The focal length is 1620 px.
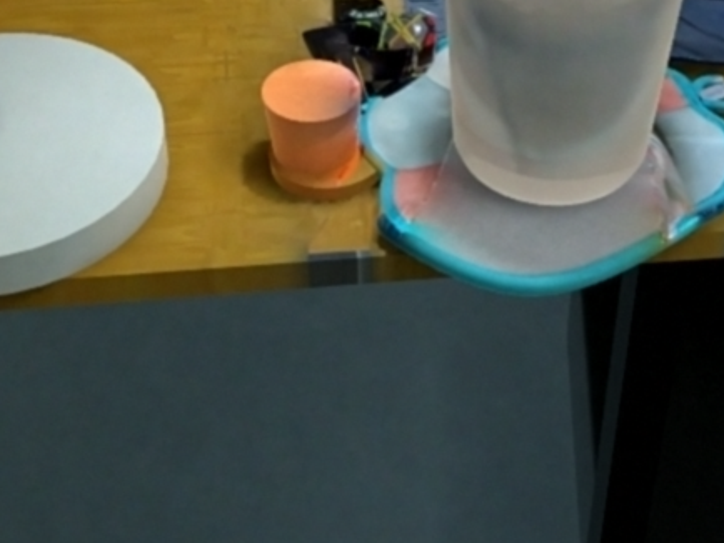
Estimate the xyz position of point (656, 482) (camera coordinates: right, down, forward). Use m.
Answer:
(0.248, 0.178, 1.365)

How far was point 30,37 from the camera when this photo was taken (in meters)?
0.856

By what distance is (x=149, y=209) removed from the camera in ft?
2.596

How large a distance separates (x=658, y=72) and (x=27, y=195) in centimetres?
29.8

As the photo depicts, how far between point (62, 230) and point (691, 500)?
75.7 centimetres

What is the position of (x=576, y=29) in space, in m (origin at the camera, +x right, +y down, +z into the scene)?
(0.093, -0.105, 0.689)

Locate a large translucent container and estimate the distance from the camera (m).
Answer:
(581, 69), 0.707 m

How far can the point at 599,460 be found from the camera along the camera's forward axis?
0.990m

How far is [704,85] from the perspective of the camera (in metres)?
0.849

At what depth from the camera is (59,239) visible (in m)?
0.748

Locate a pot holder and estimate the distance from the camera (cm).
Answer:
(517, 262), 75.1 cm

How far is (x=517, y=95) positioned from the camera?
72.6 centimetres

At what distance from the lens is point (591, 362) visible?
147.6cm

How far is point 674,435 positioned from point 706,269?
0.213 m

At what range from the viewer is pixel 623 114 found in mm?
737

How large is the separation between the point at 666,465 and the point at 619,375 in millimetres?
492

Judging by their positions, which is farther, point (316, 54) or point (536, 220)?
point (316, 54)
